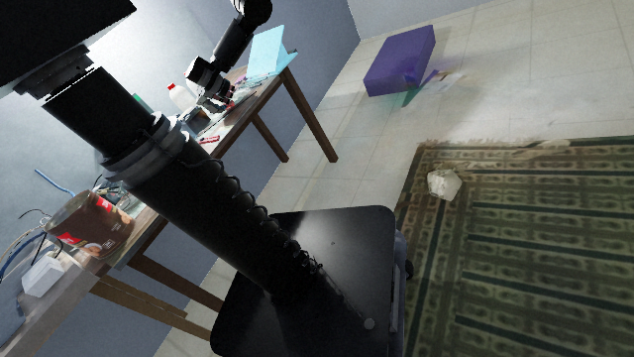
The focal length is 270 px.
Estimate how far from the lens the spot at pixel x=241, y=302 is.
a) 8.8 centimetres b) 19.4 centimetres c) 93.7 centimetres d) 42.6 centimetres
Answer: c
Estimate how far from the lens the spot at pixel x=56, y=217 is.
a) 47.3 centimetres b) 84.5 centimetres
Answer: b
Estimate how far from the lens the brown biscuit tin located at x=103, y=230 is.
a) 81.9 centimetres b) 146.4 centimetres
Answer: a
Estimate how far from the lens the spot at pixel x=59, y=15 is.
a) 39.0 centimetres b) 23.5 centimetres
Answer: a
Estimate how far from the lens the spot at pixel x=225, y=115 is.
a) 123.4 centimetres b) 229.8 centimetres c) 66.3 centimetres
Answer: a
Estimate how far from the lens the spot at pixel x=269, y=4 is.
a) 84.8 centimetres b) 170.0 centimetres
Answer: a
